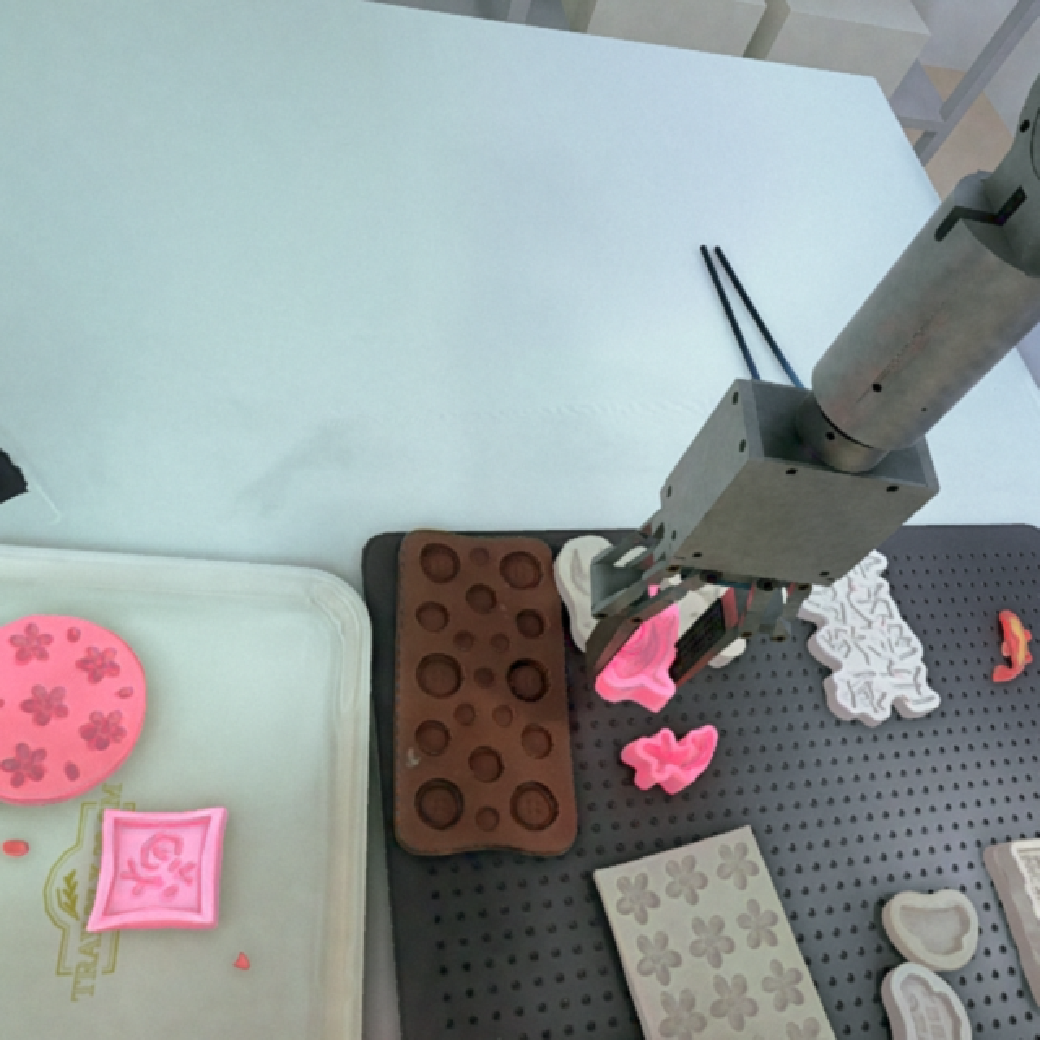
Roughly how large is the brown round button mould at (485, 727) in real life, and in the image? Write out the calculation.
True span ≈ 20.7 cm
Opposite edges: (485, 538), (485, 849)
Span in pixels = 849 - 538 = 311 px
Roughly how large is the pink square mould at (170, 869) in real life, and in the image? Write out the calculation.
True span ≈ 5.9 cm
Opposite edges: (101, 871), (220, 869)
Span in pixels = √((220 - 101)² + (871 - 869)²) = 119 px
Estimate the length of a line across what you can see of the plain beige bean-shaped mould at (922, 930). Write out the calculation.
True span ≈ 6.0 cm
Opposite edges: (885, 932), (978, 928)
Span in pixels = √((978 - 885)² + (932 - 928)²) = 93 px
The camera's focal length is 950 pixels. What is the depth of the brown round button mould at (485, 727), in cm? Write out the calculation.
Distance = focal length · true span / span in pixels = 950 · 20.7 / 311 = 63.2 cm
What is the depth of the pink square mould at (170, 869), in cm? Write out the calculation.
Distance = focal length · true span / span in pixels = 950 · 5.9 / 119 = 47.1 cm
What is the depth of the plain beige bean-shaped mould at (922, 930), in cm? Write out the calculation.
Distance = focal length · true span / span in pixels = 950 · 6.0 / 93 = 61.3 cm
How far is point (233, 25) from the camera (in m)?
0.89
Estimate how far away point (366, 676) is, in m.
0.58
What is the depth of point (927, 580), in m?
0.76
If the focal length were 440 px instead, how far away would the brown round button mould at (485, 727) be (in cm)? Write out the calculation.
Distance = focal length · true span / span in pixels = 440 · 20.7 / 311 = 29.3 cm
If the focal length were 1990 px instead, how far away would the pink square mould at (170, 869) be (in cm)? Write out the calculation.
Distance = focal length · true span / span in pixels = 1990 · 5.9 / 119 = 98.7 cm
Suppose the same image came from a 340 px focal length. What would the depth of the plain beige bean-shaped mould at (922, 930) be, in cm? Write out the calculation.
Distance = focal length · true span / span in pixels = 340 · 6.0 / 93 = 21.9 cm
